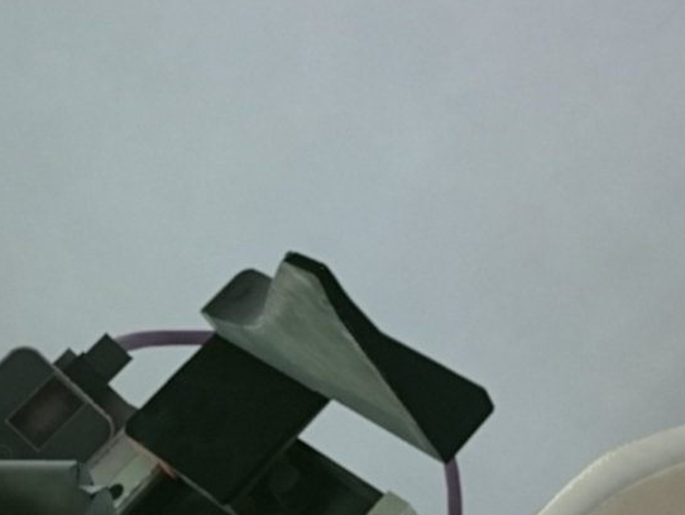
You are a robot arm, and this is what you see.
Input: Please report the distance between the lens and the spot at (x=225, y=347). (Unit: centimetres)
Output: Looks like 39.1 centimetres.
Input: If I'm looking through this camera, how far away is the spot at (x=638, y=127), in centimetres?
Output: 67.1 centimetres from the camera.
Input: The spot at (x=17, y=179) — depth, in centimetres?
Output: 77.2 centimetres.
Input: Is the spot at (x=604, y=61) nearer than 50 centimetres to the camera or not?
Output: no
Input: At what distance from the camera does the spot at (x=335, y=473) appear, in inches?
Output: Roughly 14.2 inches from the viewpoint.
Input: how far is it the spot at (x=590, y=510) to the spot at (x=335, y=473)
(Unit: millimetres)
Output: My estimate is 245 millimetres.
